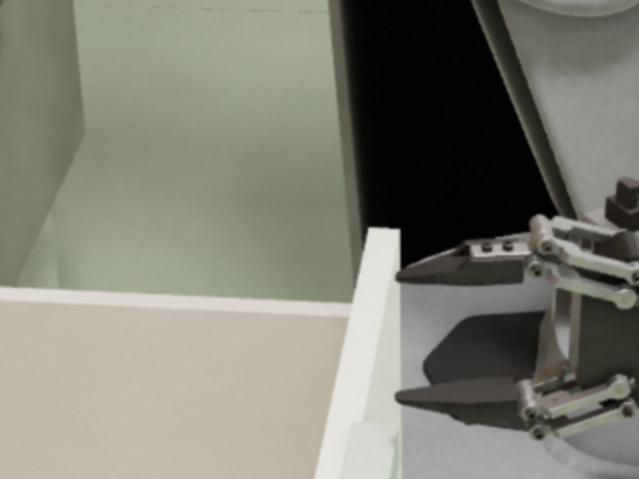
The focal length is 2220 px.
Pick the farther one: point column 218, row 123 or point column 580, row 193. It would be point column 218, row 123.
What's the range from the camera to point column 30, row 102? Around 1.80 metres.
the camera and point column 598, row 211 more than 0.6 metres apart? Yes
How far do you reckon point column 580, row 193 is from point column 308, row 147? About 1.07 metres.
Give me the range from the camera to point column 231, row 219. Its depth is about 2.35 metres.
